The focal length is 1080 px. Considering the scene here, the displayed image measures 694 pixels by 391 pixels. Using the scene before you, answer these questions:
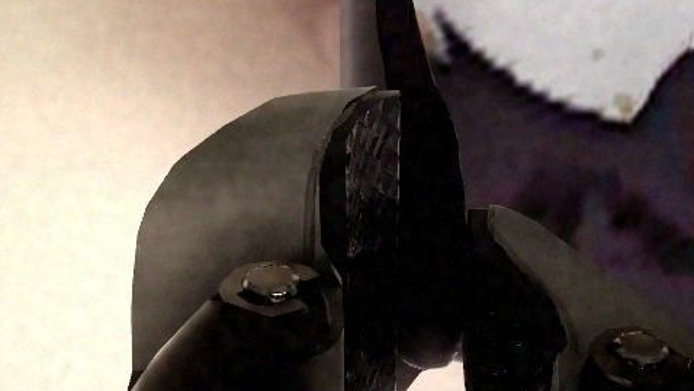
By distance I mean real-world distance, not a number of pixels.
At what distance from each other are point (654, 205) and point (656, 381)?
295mm

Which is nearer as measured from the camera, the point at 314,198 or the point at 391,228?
the point at 314,198

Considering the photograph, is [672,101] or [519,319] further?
[672,101]

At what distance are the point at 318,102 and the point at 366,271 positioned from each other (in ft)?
0.065

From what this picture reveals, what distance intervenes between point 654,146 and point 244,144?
0.283 meters

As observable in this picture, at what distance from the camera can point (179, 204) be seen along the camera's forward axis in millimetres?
101

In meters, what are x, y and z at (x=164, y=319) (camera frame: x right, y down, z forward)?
(-0.017, 0.012, 0.102)

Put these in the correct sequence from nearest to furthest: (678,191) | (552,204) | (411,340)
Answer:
1. (411,340)
2. (552,204)
3. (678,191)

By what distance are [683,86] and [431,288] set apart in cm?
25.3

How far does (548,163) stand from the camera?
34.2 cm

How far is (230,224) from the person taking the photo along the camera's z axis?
100 millimetres

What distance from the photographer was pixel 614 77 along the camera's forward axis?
1.124 ft

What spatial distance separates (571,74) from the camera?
333 millimetres

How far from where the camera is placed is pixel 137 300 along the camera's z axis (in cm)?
10.2

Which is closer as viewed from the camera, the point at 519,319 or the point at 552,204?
the point at 519,319

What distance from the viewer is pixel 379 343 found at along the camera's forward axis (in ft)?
0.418

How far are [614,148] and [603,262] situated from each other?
44 millimetres

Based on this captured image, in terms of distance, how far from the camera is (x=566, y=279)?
120mm

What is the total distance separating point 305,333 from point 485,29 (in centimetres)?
23.2

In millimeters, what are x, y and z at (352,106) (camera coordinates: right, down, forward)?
(1, -9, 111)

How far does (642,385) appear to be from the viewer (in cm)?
9.1

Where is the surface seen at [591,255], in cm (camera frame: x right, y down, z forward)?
(8.4, 2.1, 36.9)

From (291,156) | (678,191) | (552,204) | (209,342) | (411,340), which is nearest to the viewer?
(209,342)
